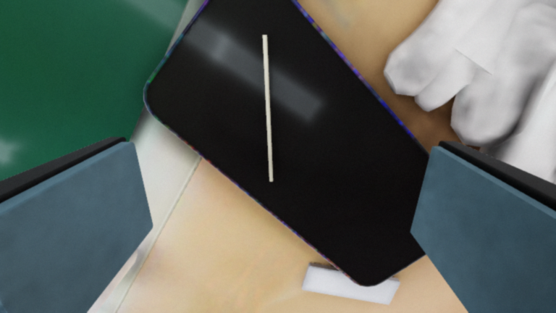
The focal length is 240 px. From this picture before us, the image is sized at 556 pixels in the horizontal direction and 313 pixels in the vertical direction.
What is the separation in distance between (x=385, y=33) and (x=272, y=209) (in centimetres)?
9.5

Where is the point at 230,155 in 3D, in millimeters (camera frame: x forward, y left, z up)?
(112, 22, 1)

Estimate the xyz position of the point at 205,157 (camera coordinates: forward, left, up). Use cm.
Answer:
(11.2, 3.3, -0.1)

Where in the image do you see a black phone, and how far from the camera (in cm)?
(359,227), 12.4 cm

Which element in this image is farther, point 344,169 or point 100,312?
point 100,312

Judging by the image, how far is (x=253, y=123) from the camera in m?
0.11

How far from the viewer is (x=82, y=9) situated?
108mm

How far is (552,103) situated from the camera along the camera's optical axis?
93 millimetres

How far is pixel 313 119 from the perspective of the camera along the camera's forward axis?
4.13 inches

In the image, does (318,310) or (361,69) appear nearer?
(361,69)

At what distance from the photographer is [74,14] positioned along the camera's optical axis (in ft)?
0.36

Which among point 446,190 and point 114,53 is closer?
point 446,190

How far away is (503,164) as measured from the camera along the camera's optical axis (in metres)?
0.05

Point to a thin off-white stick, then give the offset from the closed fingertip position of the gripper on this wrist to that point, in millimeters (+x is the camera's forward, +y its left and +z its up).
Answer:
(266,56), offset (23, 5, 48)

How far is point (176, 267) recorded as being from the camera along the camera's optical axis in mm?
155

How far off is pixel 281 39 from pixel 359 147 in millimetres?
56

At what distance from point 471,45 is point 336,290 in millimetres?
144

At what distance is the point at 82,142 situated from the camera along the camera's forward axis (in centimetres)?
13.2

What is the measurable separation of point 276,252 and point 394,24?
0.13 metres
